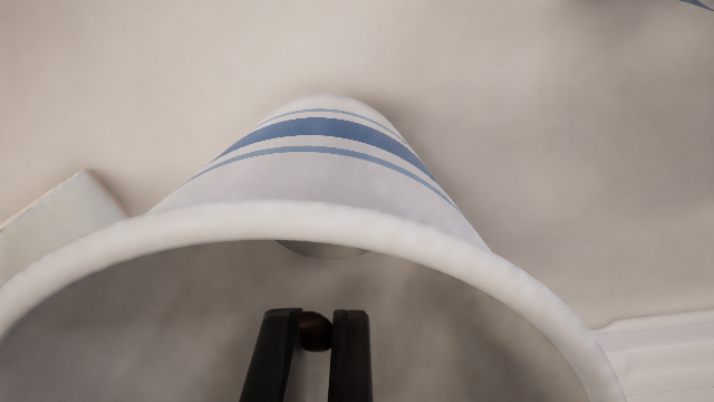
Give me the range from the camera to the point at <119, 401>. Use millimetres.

91 mm

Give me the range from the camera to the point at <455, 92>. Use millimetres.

153 mm

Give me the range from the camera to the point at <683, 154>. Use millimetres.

163 mm

